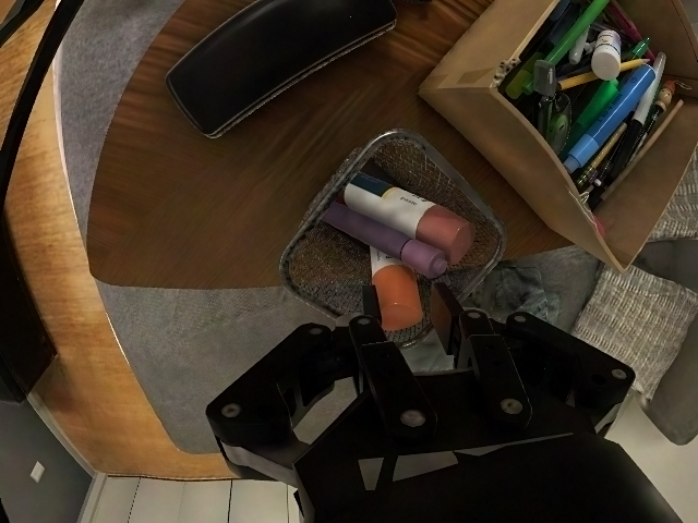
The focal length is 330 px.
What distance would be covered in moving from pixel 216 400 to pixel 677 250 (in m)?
1.573

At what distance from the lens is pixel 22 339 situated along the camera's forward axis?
97.9 centimetres

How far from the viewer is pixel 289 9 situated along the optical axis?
0.161 meters

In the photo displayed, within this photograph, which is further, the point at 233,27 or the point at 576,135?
the point at 576,135

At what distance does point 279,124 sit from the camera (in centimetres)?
22.4

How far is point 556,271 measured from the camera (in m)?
0.876

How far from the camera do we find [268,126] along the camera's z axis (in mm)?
223

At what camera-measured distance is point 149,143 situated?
8.29 inches

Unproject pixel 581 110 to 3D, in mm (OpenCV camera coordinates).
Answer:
(203, -132, 218)

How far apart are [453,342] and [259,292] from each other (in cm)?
68.5

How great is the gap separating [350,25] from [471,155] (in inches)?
5.73

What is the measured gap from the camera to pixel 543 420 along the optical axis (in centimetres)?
6.9

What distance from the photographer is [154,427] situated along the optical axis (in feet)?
4.893

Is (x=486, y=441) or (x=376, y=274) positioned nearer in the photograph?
(x=486, y=441)

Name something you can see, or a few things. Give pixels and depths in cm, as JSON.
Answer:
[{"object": "purple marker", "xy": [372, 227], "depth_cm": 20.1}, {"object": "blue highlighter", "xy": [645, 80], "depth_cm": 16.3}, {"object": "glue stick", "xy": [606, 37], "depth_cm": 15.7}, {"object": "black glasses case", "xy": [212, 67], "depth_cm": 16.9}, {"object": "mesh pencil cup", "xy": [353, 165], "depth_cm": 13.8}, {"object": "pink capped glue", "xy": [394, 205], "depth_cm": 19.6}]

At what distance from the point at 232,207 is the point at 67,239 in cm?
136.2

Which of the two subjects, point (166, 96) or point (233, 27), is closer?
point (233, 27)

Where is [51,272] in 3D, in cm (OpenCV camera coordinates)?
(-135.3, 5.2, 107.9)
